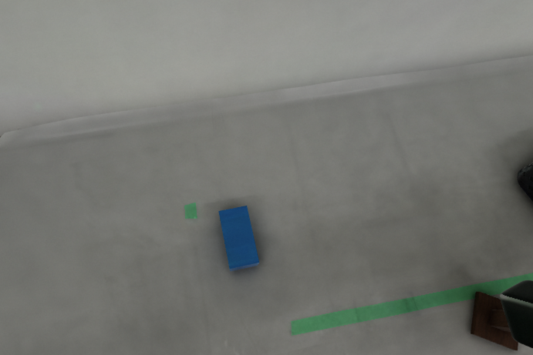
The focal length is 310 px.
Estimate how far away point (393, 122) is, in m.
0.530
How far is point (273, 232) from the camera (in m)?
0.460
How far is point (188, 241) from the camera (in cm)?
45.0
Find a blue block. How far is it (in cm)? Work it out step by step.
Position in the image: (244, 239)
Edge pixels: (232, 208), (244, 267)
Size in the image = √((244 - 232)² + (267 - 208)²) = 60 px
Real size ≈ 8.2 cm
Distance = focal length · real size / size in the image = 310 · 8.2 / 60 = 42.4 cm
